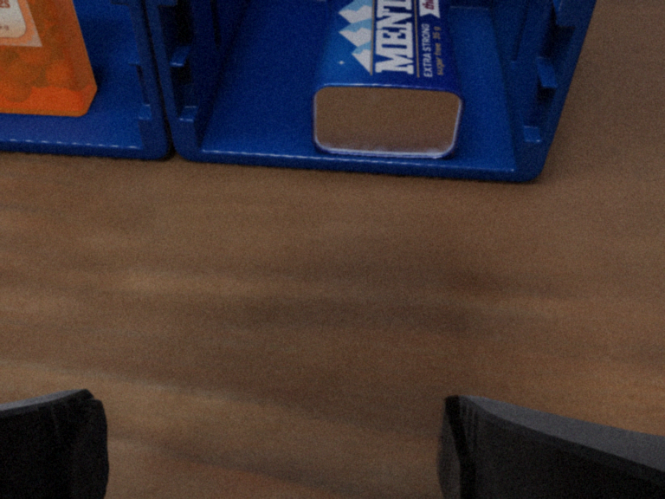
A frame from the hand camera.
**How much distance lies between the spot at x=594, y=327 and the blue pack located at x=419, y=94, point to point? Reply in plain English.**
About 0.069 m apart.

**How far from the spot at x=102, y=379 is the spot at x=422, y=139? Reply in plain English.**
0.098 m

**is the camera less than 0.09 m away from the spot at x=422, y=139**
no

